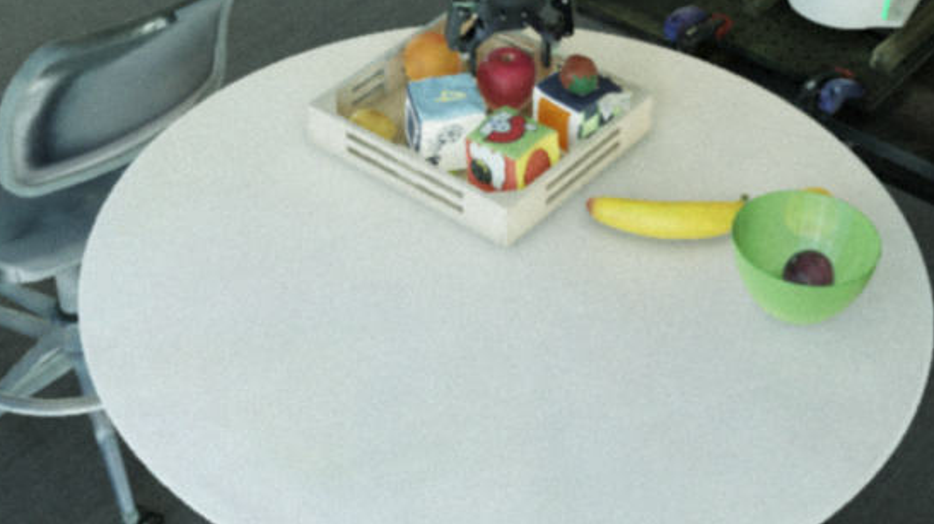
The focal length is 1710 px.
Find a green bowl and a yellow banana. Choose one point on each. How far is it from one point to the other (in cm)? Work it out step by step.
Green bowl: at (770, 215), depth ≈ 183.0 cm
Yellow banana: at (712, 217), depth ≈ 186.9 cm
Difference in the image plane ≈ 5.6 cm
Depth difference = 186.9 − 183.0 = 3.9 cm
Total distance = √(difference in the image plane² + depth difference²) = √(5.6² + 3.9²) = 6.8 cm
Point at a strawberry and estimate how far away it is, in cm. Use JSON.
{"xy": [579, 82], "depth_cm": 195.1}
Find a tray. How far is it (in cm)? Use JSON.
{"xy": [525, 205], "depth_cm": 187.4}
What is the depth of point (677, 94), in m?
2.113
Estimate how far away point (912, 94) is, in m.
2.227
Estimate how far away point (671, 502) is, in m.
1.585
